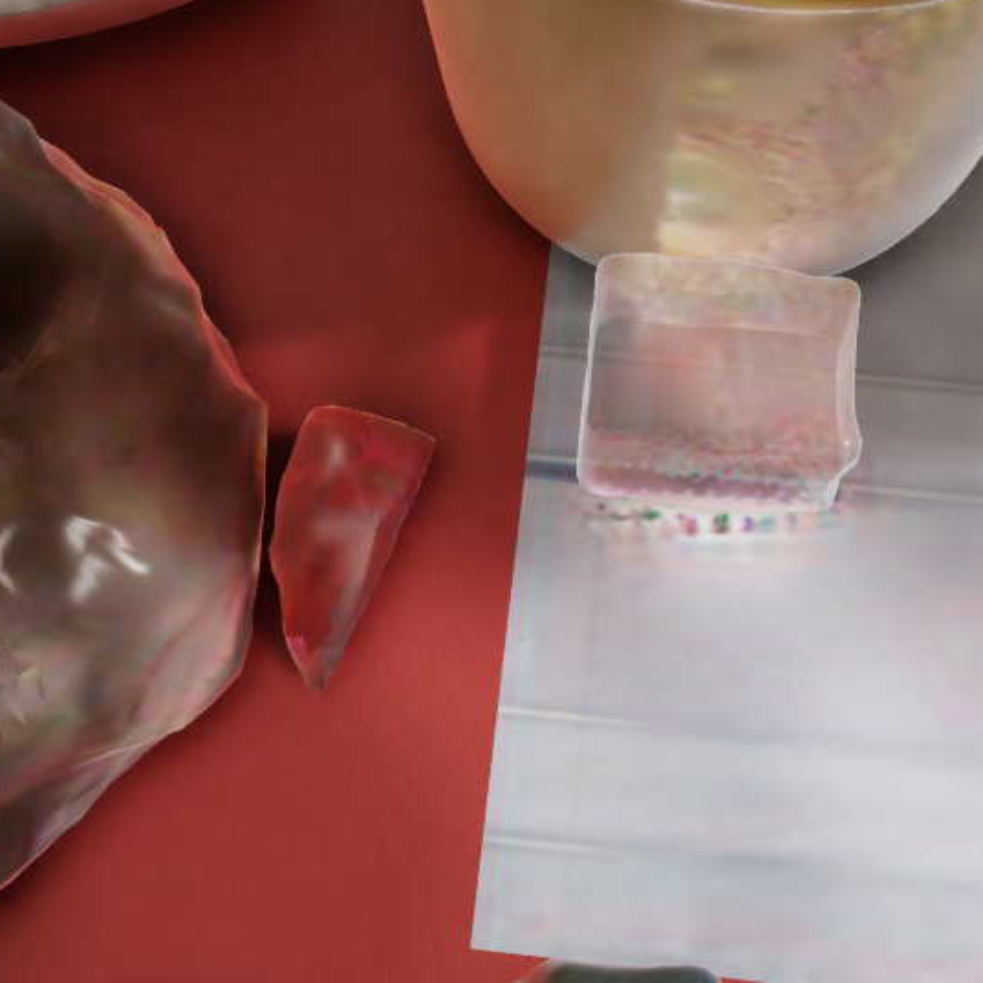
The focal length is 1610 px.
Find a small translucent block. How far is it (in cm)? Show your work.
Pixel: (714, 429)
Opposite edges: (586, 369), (854, 395)
Apparent span = sqrt((854 - 586)**2 + (395 - 369)**2) = 269 px
Real span ~ 3.3 cm
Distance = focal length * real span / apparent span = 1610 * 3.3 / 269 = 19.8 cm
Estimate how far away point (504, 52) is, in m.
0.186
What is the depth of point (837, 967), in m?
0.193
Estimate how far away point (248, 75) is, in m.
0.243
